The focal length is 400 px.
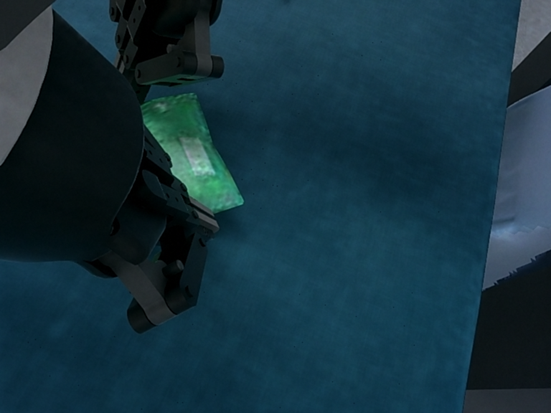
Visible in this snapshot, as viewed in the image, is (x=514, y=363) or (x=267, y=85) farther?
(x=514, y=363)

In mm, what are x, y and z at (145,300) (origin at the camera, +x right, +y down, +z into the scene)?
(-49, 35, 152)

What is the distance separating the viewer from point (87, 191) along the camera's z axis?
0.11m

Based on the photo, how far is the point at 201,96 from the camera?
35.8cm

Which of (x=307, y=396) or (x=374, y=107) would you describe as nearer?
(x=307, y=396)

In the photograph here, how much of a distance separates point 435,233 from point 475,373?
11.21 inches

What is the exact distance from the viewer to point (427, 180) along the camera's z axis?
35.9 cm

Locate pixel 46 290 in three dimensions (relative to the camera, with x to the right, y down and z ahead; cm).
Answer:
(-15.4, 5.7, 26.9)

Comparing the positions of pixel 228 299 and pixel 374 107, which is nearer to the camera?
pixel 228 299

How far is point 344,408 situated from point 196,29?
9.84 inches

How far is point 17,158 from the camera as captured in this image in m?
0.09

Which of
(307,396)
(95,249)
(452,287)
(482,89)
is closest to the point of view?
(95,249)

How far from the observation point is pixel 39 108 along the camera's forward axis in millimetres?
89

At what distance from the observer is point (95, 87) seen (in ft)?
0.35

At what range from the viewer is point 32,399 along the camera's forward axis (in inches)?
9.54

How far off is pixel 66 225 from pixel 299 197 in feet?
0.76

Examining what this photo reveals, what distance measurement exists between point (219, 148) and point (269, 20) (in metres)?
0.17

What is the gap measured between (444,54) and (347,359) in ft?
1.11

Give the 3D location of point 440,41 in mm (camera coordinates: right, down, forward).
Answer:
(182, -182, 442)

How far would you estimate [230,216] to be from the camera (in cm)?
31.4

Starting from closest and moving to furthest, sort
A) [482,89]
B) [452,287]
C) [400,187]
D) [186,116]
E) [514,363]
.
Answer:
[186,116] < [452,287] < [400,187] < [482,89] < [514,363]

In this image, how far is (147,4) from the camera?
0.21 m

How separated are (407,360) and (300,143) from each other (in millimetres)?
193
